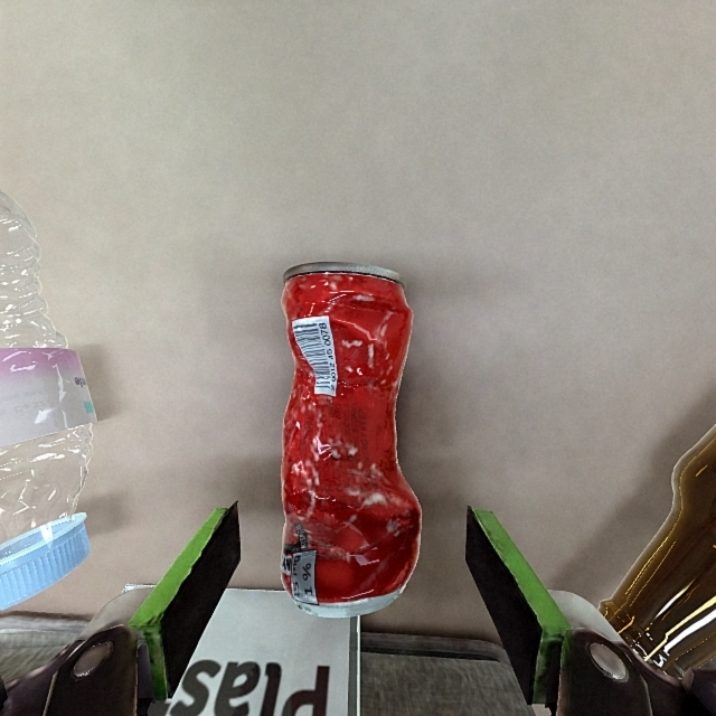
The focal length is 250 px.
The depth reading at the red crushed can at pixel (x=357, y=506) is 8.7 cm.
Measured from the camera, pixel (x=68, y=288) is 13.2 cm away.
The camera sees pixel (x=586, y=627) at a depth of 6.0 cm.
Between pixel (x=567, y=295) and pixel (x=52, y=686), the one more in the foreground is pixel (x=52, y=686).
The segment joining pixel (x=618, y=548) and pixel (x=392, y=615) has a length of 12.5 cm.
